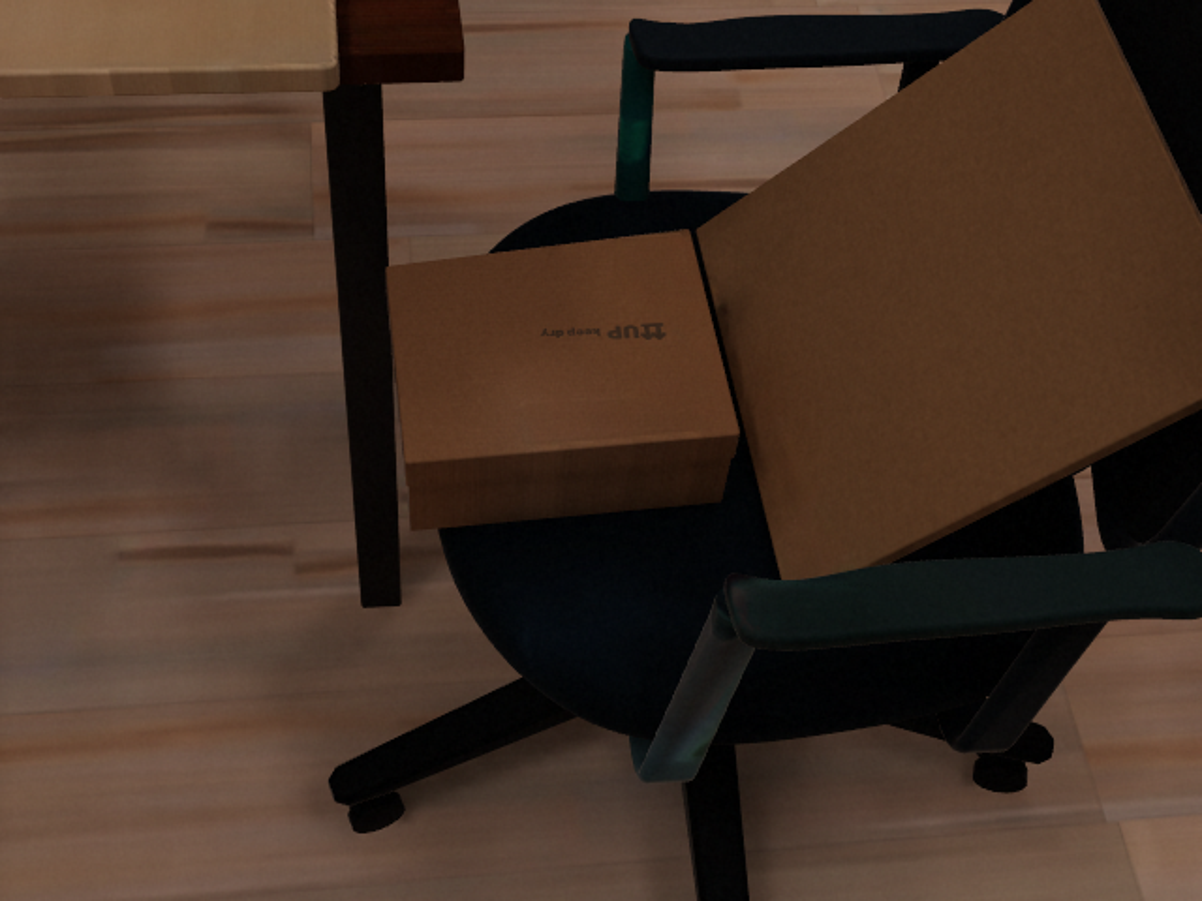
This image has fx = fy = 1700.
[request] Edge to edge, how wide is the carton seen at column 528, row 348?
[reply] 225 mm.
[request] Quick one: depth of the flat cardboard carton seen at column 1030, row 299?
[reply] 1099 mm.
